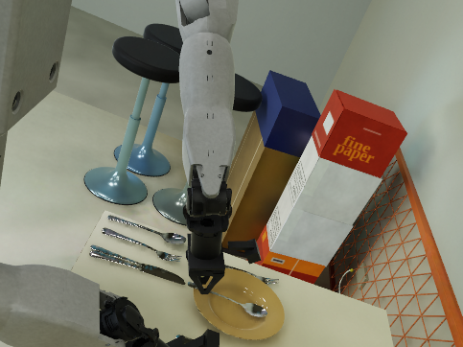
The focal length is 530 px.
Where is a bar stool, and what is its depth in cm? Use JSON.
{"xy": [159, 64], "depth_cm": 226.0}
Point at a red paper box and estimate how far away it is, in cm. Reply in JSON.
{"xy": [367, 140], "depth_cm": 207.8}
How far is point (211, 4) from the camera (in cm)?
101.0
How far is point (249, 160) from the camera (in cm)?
249.4
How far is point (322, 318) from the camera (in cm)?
134.8
